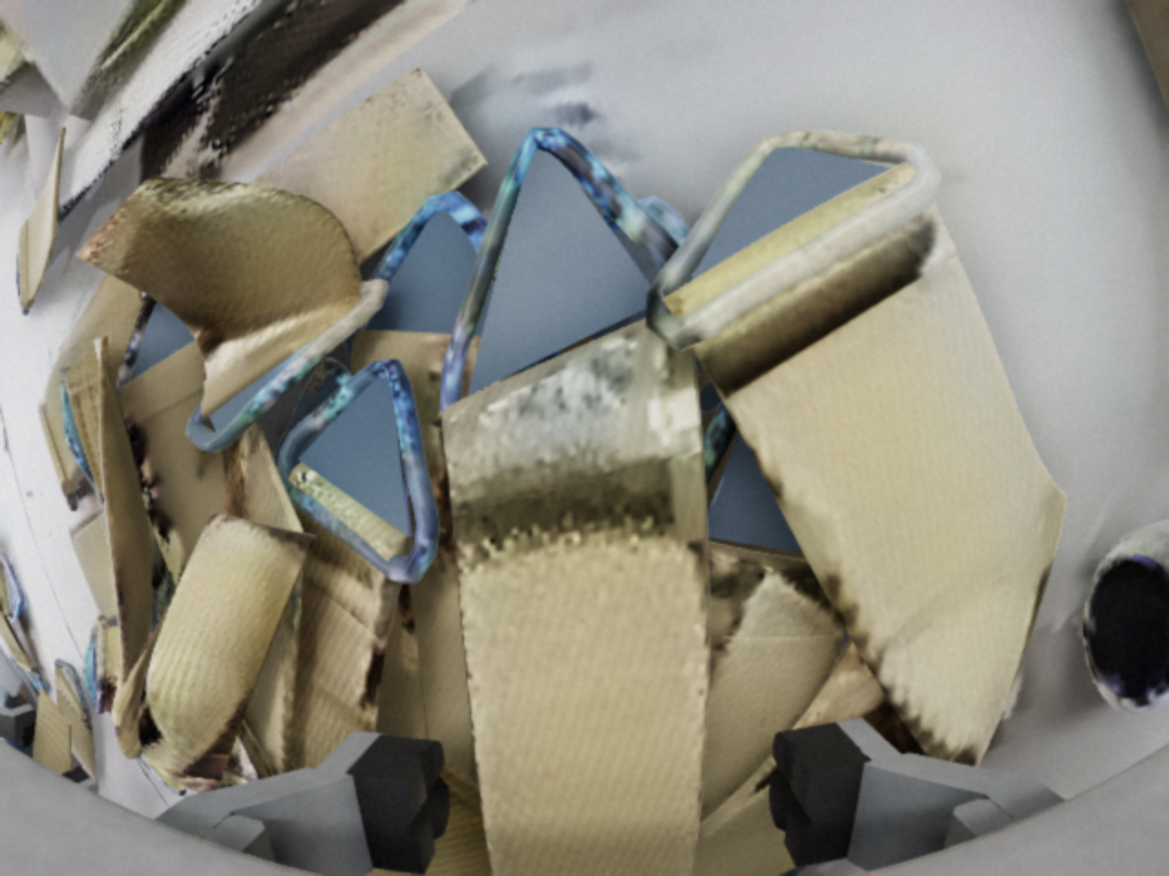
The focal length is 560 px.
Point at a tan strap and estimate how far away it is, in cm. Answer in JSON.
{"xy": [598, 659], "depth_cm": 7.9}
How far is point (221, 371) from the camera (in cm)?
10.1
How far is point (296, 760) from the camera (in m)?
0.111
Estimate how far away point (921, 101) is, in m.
0.079
